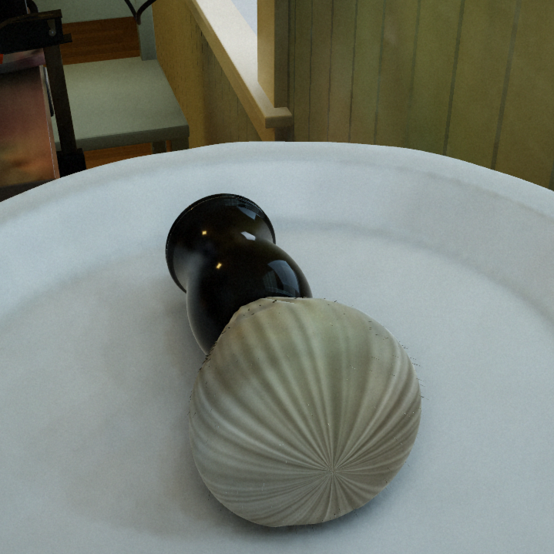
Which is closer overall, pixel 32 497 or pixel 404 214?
pixel 32 497

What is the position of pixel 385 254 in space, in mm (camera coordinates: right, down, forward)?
(37, -8, 294)

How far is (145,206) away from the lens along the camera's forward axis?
307mm

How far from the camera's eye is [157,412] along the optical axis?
234 mm

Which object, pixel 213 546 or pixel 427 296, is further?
pixel 427 296

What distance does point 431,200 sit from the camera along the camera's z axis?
29.8 centimetres

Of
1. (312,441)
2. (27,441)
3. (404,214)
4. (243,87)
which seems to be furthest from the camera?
(243,87)

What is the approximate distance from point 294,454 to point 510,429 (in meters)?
0.072

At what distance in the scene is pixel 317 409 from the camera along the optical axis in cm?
17.7

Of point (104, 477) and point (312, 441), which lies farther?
point (104, 477)

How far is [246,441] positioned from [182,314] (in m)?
0.096

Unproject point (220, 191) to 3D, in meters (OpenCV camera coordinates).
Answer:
(-0.020, -0.031, 0.313)

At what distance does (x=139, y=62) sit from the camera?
1.981 m

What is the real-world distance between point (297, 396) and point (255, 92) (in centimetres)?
118.2

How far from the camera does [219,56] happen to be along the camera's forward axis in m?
1.674

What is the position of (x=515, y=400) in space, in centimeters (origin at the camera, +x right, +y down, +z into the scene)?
(6.5, 3.3, 23.2)

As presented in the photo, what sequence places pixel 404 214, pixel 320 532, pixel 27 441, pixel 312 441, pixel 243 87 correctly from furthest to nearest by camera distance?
pixel 243 87 > pixel 404 214 > pixel 27 441 > pixel 320 532 > pixel 312 441

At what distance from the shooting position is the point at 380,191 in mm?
306

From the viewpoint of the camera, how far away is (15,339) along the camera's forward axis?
0.864 ft

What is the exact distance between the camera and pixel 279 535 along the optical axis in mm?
199

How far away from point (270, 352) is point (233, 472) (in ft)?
0.092

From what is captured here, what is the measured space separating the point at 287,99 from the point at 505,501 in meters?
1.104

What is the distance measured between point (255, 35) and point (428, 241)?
1330 millimetres
